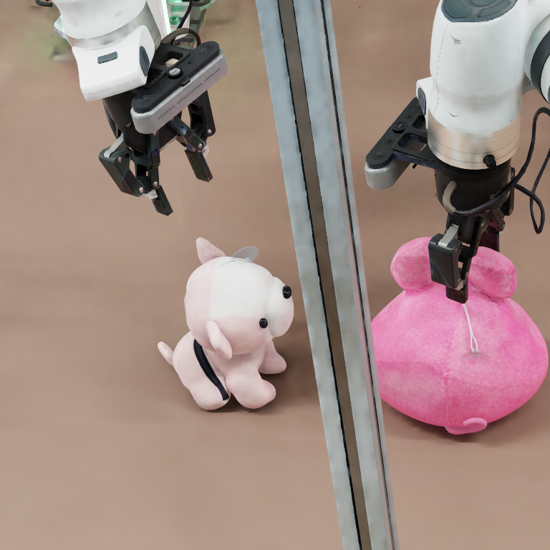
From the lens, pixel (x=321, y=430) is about 2.1 metres away.
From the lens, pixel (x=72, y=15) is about 1.9 metres away.
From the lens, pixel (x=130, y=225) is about 2.4 metres away.
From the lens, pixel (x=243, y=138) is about 2.5 metres away.
